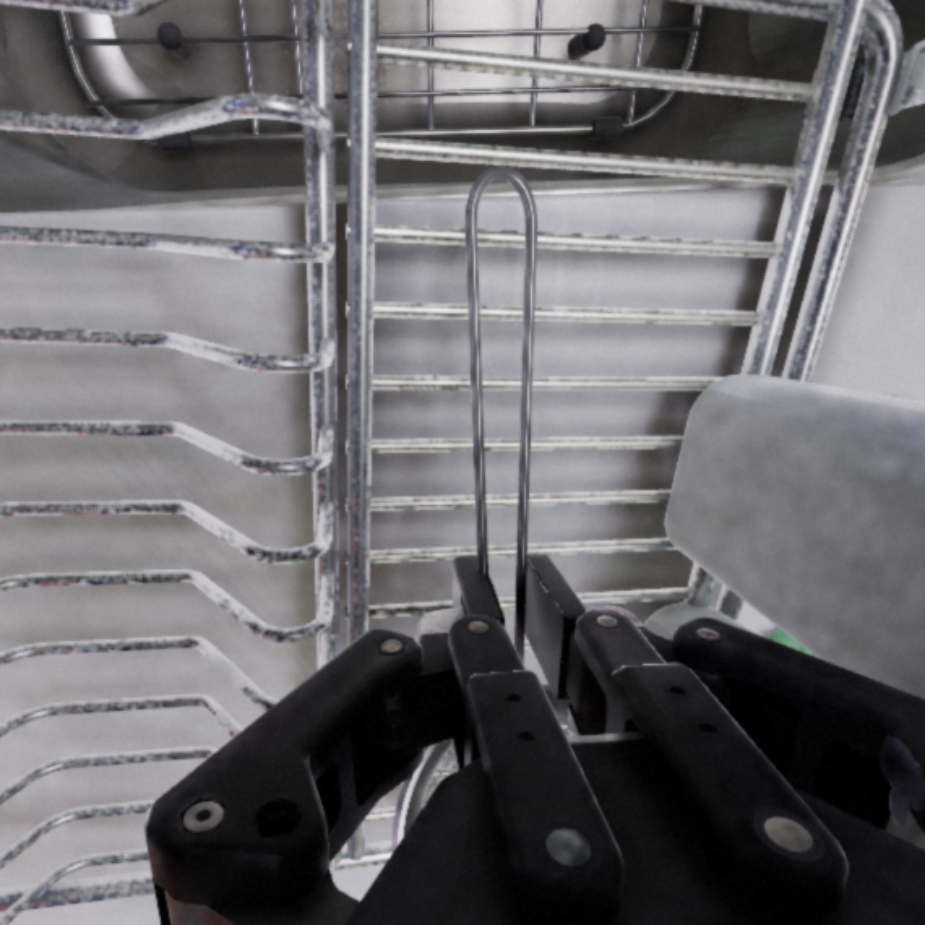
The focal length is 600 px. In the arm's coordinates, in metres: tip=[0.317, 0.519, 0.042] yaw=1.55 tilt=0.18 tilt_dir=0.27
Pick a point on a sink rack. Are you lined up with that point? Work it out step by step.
Sink rack: pixel (172, 38)
Where the gripper would land: (461, 502)
Gap right in the image ≈ -0.120 m
Gap up in the image ≈ 0.172 m
Image right, in the arm's axes = (cos(yaw), sin(yaw)) = (cos(1.55), sin(1.55)) = (0.021, 1.000)
Image up, in the arm's axes = (-sin(yaw), cos(yaw)) = (-1.000, 0.021)
Move = gap right × image right + gap up × image up = -0.120 × (0.021, 1.000) + 0.172 × (-1.000, 0.021) = (-0.175, -0.116) m
New position = tip + move = (0.317, 0.519) + (-0.175, -0.116) = (0.142, 0.403) m
Distance to move = √((-0.175)² + (-0.116)²) = 0.210 m
Lined up (within 0.02 m)? 0.210 ≥ 0.02, so no
